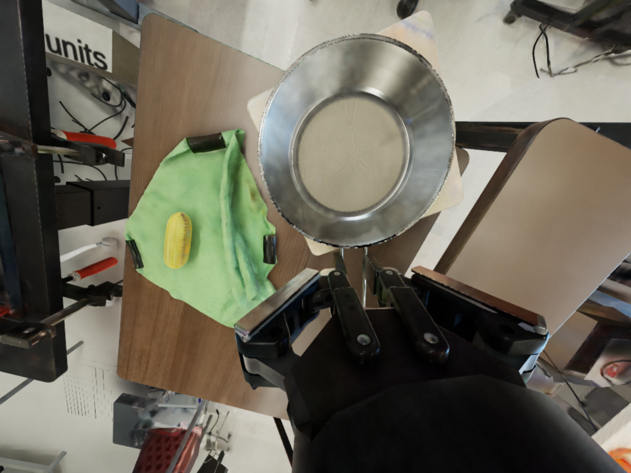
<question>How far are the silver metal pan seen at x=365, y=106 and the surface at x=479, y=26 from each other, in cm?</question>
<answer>113.5 cm</answer>
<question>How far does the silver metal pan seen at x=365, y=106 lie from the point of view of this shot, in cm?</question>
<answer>14.5 cm</answer>
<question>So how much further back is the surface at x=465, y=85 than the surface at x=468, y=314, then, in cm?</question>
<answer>72.5 cm</answer>
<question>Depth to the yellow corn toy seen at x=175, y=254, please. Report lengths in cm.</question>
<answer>28.0 cm</answer>
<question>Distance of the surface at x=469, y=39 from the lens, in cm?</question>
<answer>77.3 cm</answer>
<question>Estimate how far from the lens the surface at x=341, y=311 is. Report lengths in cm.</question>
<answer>8.8 cm</answer>
